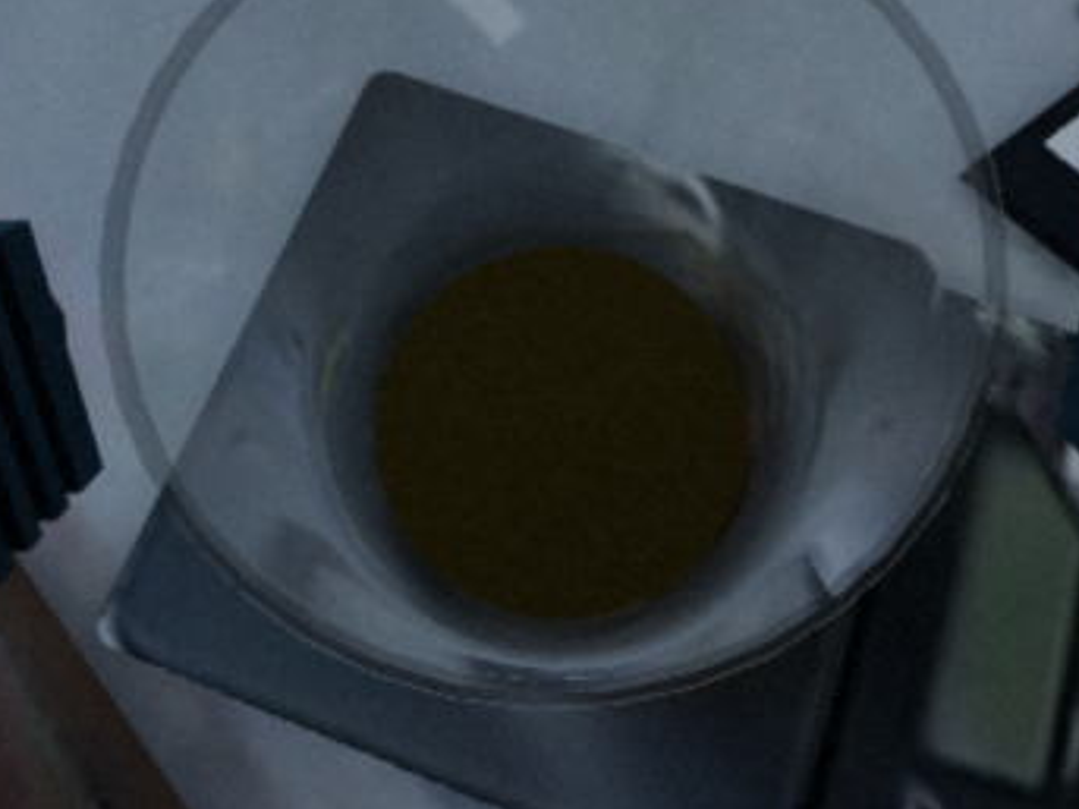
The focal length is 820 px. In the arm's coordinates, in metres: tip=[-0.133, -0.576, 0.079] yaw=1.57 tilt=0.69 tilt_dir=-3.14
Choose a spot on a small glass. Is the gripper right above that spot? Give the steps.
Small glass: at (583, 391)
Going straight down, the gripper lands at: (568, 445)
Error right in the picture: about 0.003 m
Error up in the picture: about 0.009 m
Picture right, in the arm's axes = (cos(yaw), sin(yaw)) = (cos(1.57), sin(1.57)) = (0.001, 1.000)
Picture up, in the arm's axes = (-sin(yaw), cos(yaw)) = (-1.000, 0.001)
Move = error right * picture right + error up * picture up = 0.003 * (0.001, 1.000) + 0.009 * (-1.000, 0.001) = (-0.009, 0.003) m
Target = tip + move = (-0.133, -0.576) + (-0.009, 0.003) = (-0.142, -0.573) m
Distance to move = sqrt((-0.009)^2 + 0.003^2) = 0.009 m
Lined up (within 0.02 m)? 0.009 < 0.02, so yes
